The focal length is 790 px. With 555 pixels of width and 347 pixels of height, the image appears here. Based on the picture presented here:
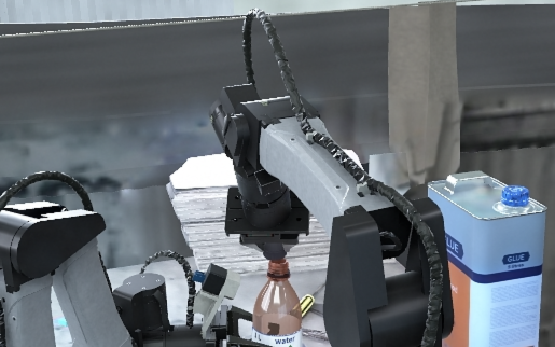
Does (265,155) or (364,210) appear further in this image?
(265,155)

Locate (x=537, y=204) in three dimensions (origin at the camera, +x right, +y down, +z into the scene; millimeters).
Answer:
(379, 45, 1156)

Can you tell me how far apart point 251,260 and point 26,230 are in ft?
2.934

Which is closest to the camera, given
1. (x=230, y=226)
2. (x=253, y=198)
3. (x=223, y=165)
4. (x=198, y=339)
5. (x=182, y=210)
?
(x=253, y=198)

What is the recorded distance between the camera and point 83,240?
2.935ft

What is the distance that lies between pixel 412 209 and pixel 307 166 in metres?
0.121

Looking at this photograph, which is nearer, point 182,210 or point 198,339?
point 198,339

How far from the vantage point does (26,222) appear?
83.9 centimetres

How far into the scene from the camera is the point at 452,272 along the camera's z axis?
1207mm

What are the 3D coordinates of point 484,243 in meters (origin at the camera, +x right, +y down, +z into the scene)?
(0.291, 0.098, 1.115)

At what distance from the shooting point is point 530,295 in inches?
45.65

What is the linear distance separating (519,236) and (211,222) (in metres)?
0.728

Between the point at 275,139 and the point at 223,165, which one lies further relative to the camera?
the point at 223,165

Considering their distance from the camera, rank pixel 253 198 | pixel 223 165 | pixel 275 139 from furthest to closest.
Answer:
pixel 223 165
pixel 253 198
pixel 275 139

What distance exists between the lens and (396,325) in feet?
2.087

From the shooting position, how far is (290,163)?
745 mm

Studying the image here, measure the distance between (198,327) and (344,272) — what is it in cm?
49.4

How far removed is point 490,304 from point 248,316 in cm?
35.1

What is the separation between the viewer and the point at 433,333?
0.629 m

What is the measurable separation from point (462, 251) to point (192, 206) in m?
0.674

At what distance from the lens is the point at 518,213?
3.655ft

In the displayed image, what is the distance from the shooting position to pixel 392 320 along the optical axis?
25.01 inches

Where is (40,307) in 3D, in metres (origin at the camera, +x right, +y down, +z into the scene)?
(-0.265, 0.150, 0.882)
